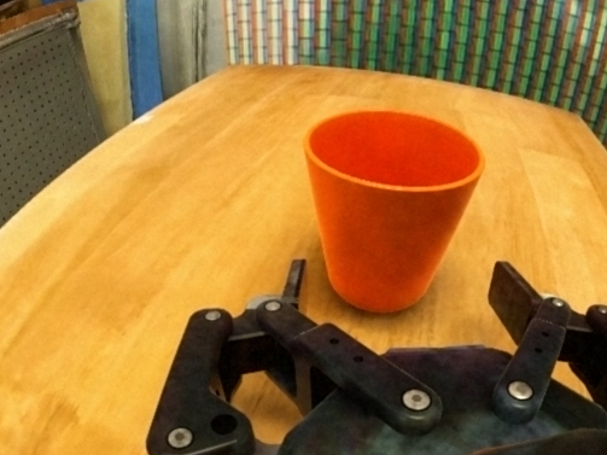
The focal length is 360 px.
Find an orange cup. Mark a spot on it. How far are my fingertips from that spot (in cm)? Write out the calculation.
Where the fingertips would meet: pixel (399, 266), depth ≈ 17.2 cm
Orange cup: pixel (421, 165), depth ≈ 18.5 cm
Forward = object depth − fingertip depth = 18.5 − 17.2 = 1.3 cm
Right of the fingertips ≈ 1.5 cm
Down from the fingertips ≈ -5.3 cm
Total distance = √(forward² + right² + down²) = √(1.3² + 1.5² + (-5.3)²) = 5.7 cm
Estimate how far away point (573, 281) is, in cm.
20.5
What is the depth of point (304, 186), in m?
0.272
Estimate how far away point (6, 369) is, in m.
0.144
